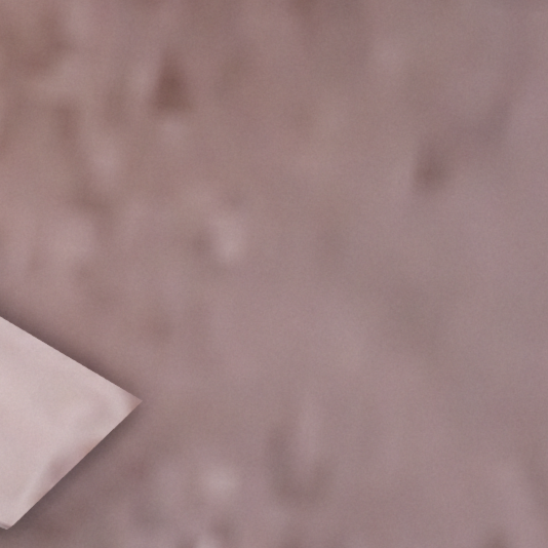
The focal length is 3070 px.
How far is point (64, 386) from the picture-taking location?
347 millimetres

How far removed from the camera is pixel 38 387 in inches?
13.65

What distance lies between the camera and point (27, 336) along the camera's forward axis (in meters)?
0.35

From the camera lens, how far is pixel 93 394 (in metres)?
0.35

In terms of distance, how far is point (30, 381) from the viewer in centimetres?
34.7

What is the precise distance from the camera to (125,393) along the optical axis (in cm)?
34.7

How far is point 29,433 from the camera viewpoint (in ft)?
1.13
